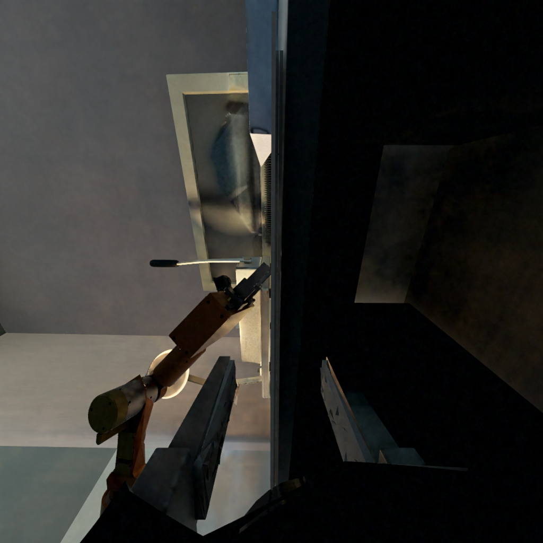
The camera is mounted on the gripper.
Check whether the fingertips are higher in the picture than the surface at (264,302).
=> no
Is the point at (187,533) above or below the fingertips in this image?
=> below
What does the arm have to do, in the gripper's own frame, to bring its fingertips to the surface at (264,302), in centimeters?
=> left by 1.8cm, down by 9.3cm, forward by 36.9cm
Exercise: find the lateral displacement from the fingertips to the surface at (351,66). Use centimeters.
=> right by 12.3cm
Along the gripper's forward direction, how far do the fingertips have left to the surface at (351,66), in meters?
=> 0.285m
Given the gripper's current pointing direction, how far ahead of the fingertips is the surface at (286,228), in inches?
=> 2.1in
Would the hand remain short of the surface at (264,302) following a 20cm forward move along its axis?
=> yes
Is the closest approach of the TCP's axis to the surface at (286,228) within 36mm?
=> no
